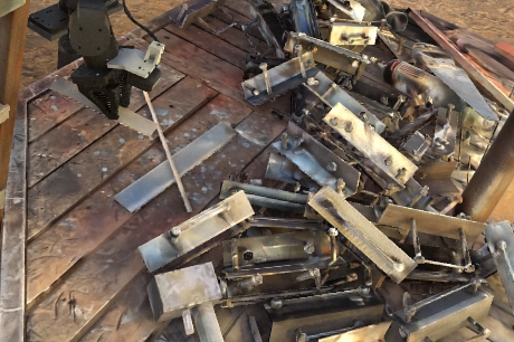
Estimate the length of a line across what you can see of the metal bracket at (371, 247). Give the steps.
True size ~ 17.3 cm
Edge pixels: (311, 194), (404, 277)
Size in pixels = sqrt((404 - 311)**2 + (277 - 194)**2) = 125 px
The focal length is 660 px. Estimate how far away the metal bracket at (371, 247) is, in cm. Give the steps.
Depth = focal length * true size / size in pixels = 660 * 17.3 / 125 = 91.3 cm
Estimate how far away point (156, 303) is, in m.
0.831
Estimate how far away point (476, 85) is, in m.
1.548
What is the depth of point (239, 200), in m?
0.923
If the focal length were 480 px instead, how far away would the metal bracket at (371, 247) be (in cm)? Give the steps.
Depth = focal length * true size / size in pixels = 480 * 17.3 / 125 = 66.4 cm
